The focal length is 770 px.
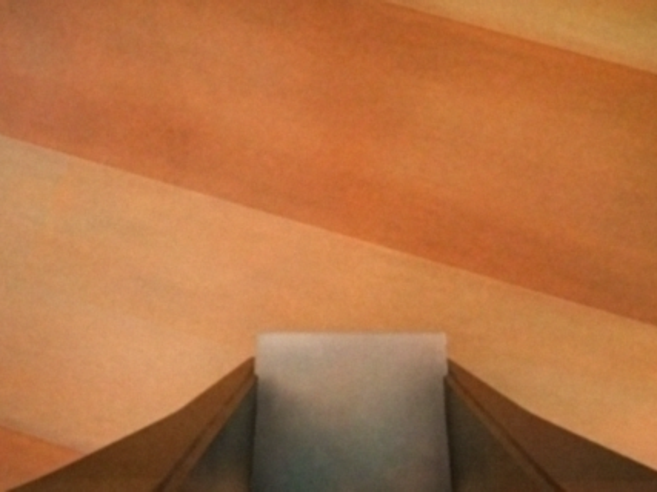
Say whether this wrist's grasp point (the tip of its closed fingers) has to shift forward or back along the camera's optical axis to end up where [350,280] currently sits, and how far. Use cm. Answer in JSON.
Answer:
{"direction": "forward", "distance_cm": 3.7}

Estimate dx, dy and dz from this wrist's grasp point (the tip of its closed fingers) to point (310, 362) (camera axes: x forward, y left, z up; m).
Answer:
(-0.017, 0.005, 0.005)

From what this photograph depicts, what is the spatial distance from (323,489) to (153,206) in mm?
86

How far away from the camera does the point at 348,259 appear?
0.550 ft

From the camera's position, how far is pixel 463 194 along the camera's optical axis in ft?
0.563

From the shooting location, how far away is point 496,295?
165mm

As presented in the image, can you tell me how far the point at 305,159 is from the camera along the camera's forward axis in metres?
0.174

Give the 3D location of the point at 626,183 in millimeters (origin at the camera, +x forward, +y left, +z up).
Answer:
(172, -67, 14)

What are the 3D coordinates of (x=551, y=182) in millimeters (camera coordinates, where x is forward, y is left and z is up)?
(172, -50, 14)

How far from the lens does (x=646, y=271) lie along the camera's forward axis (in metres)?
0.166

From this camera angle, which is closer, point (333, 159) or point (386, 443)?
point (386, 443)

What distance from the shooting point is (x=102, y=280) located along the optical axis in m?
0.167

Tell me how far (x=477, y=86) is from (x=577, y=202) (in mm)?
35

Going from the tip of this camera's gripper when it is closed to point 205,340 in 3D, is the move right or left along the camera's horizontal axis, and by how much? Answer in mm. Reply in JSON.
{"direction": "left", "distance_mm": 28}

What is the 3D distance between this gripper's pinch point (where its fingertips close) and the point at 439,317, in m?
0.041

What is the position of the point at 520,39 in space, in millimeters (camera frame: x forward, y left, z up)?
(183, -46, 49)

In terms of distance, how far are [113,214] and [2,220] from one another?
2.4cm

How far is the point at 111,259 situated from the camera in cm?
16.8

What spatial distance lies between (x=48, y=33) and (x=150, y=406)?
93mm

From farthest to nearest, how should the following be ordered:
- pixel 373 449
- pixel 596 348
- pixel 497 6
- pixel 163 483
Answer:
1. pixel 497 6
2. pixel 596 348
3. pixel 373 449
4. pixel 163 483

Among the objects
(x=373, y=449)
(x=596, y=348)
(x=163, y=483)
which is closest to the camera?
(x=163, y=483)

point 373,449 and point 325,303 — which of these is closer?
point 373,449

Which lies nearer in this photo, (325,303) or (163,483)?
(163,483)

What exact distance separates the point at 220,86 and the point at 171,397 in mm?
72

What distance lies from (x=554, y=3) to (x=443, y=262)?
0.071m

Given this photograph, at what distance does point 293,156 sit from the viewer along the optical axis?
6.87 inches

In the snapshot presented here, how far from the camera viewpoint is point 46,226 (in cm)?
17.0
